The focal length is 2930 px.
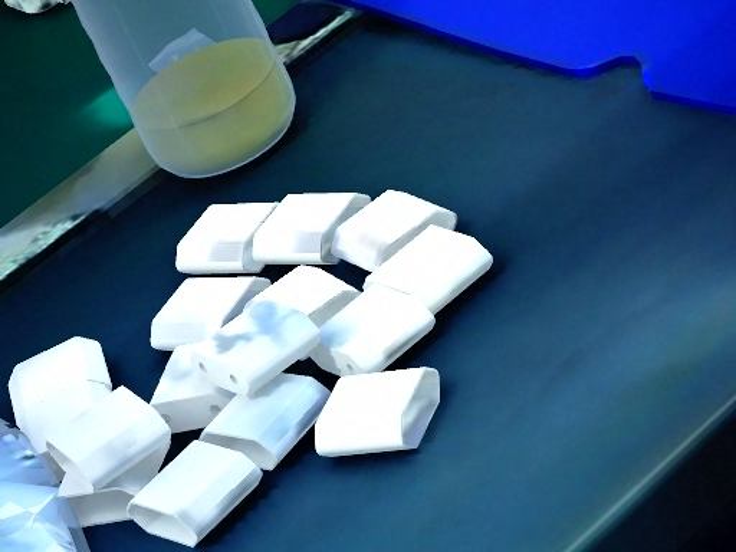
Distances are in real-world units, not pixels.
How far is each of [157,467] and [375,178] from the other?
0.548 feet

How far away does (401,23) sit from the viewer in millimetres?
1160

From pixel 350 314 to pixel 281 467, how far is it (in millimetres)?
63

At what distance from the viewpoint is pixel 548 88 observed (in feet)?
3.51

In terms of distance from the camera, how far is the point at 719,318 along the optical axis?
0.91m

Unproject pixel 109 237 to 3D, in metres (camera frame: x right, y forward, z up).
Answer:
(-0.098, 1.109, 0.014)

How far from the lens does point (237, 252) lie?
40.79 inches

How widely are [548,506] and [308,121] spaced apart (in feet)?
0.99

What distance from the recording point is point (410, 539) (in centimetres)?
87.5

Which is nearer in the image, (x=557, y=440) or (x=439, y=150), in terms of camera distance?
(x=557, y=440)

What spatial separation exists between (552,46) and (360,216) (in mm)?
116

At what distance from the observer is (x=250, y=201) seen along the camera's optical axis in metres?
1.09

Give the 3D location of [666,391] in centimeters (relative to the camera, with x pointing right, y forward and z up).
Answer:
(9.0, 88.5, -3.5)

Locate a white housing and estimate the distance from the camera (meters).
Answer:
[189, 502], 0.913 meters

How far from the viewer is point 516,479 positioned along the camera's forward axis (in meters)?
0.88

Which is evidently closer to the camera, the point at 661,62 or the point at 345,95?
the point at 661,62

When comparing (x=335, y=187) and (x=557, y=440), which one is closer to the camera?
(x=557, y=440)

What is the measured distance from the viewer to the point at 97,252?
3.621 ft
